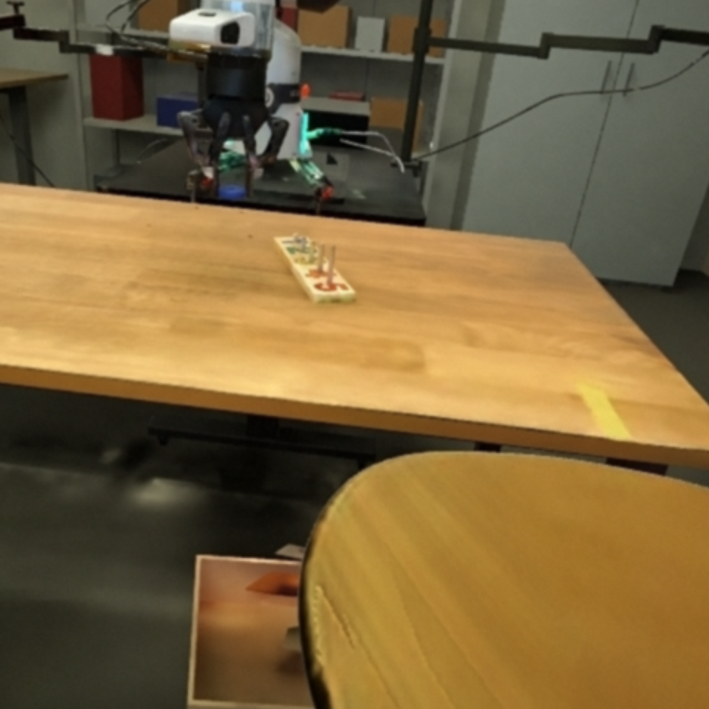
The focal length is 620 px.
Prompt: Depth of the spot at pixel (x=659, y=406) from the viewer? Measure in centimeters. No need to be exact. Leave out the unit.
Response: 61

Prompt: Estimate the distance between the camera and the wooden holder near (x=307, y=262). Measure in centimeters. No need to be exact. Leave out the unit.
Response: 82

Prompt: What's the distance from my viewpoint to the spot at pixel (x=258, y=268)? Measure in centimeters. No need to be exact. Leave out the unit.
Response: 82

